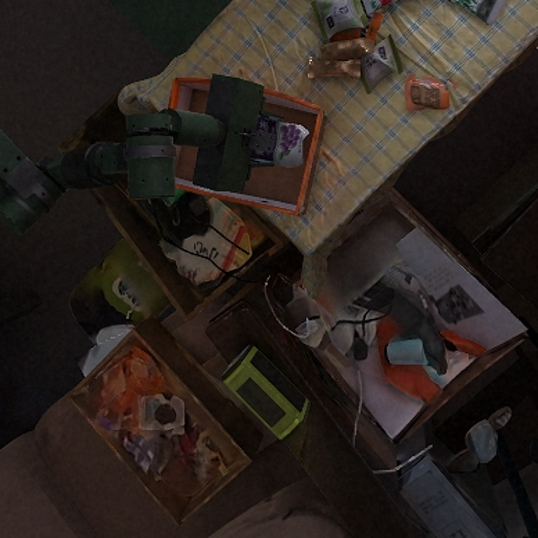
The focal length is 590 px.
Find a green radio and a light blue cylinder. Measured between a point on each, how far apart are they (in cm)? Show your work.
Green radio: at (283, 400), depth ≈ 100.6 cm
Light blue cylinder: at (408, 354), depth ≈ 114.9 cm
Offset in the image plane ≈ 24.8 cm
Depth offset = 114.9 - 100.6 = 14.3 cm
Straight-line distance = √(offset in the image plane² + depth offset²) = √(24.8² + 14.3²) = 28.6 cm
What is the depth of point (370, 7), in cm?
96.7
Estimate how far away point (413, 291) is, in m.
1.18
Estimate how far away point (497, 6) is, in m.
0.94
